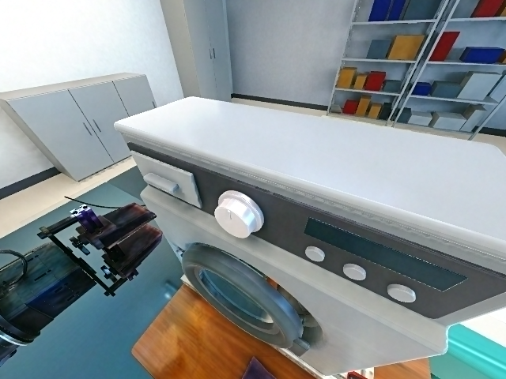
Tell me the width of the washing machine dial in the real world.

Roughly 49 millimetres.

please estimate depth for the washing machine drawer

Roughly 205 millimetres from the viewpoint.

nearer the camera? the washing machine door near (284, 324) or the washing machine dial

The washing machine dial is closest.

